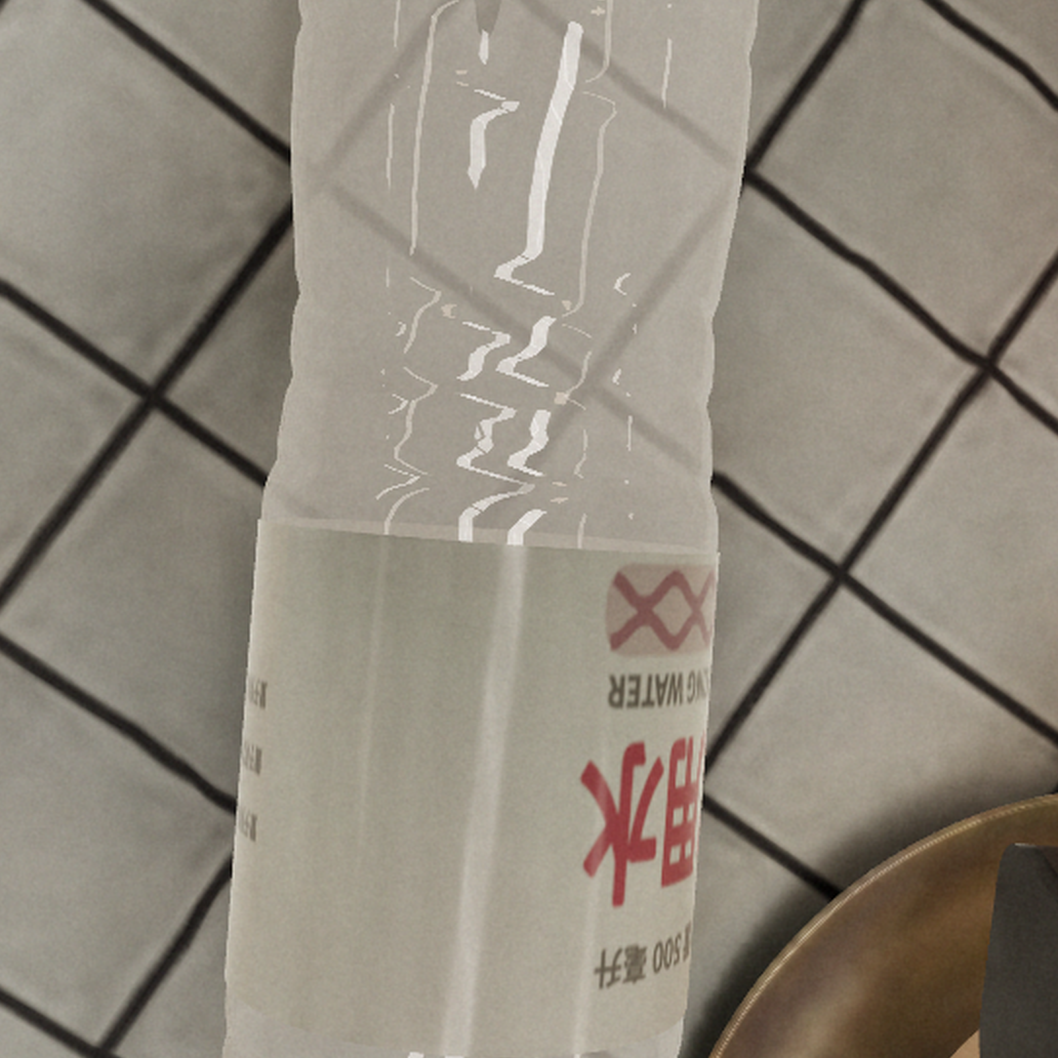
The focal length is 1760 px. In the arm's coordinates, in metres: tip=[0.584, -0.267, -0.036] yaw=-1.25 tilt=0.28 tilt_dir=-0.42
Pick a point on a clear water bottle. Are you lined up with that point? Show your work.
Clear water bottle: at (524, 4)
Where the gripper would land: (417, 807)
Error right in the image ~ 0.006 m
Error up in the image ~ 0.087 m
Image right, in the arm's axes = (cos(yaw), sin(yaw)) = (cos(-1.25), sin(-1.25)) = (0.315, -0.949)
Image up, in the arm's axes = (-sin(yaw), cos(yaw)) = (0.949, 0.315)
Move = error right * image right + error up * image up = 0.006 * (0.315, -0.949) + 0.087 * (0.949, 0.315) = (0.084, 0.022) m
New position = tip + move = (0.584, -0.267) + (0.084, 0.022) = (0.668, -0.245) m
Distance to move = sqrt(0.084**2 + 0.022**2) = 0.087 m
Lined up (within 0.02 m)? 0.087 >= 0.02, so no
